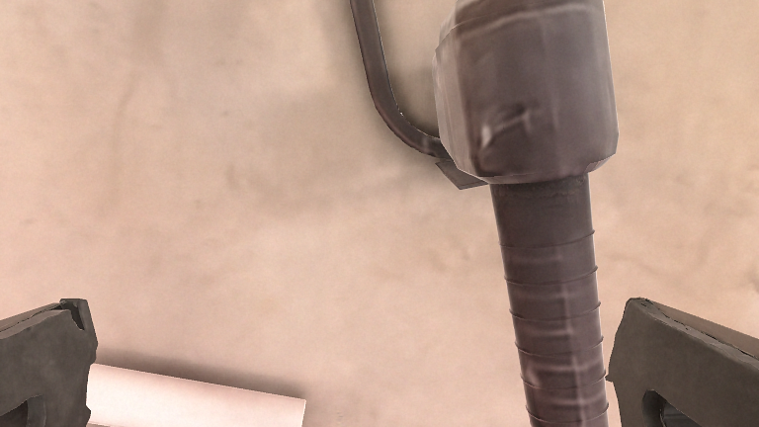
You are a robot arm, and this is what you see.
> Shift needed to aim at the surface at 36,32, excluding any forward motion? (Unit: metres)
left by 0.168; up by 0.011
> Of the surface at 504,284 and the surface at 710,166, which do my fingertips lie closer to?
surface at 504,284
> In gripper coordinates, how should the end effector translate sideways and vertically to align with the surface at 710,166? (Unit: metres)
right by 0.193; down by 0.062
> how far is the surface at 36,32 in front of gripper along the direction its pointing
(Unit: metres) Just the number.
0.213
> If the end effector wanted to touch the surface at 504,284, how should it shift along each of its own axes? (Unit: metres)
right by 0.079; down by 0.128; forward by 0.192
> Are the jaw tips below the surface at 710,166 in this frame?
yes
